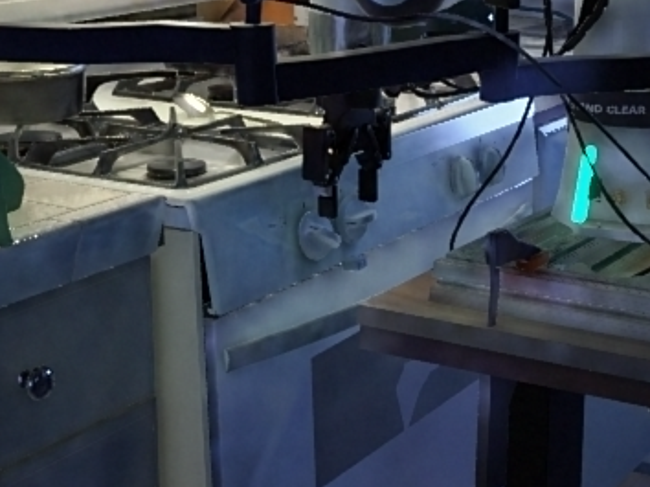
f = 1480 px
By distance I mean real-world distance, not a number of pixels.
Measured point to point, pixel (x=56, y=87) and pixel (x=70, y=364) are 0.4 m apart.
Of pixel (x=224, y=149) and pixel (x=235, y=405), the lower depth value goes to pixel (x=235, y=405).
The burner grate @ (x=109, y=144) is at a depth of 1.7 m.
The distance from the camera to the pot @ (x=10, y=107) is 1.7 m.
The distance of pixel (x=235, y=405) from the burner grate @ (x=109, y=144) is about 0.4 m.
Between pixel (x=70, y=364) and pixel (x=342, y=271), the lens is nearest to pixel (x=70, y=364).
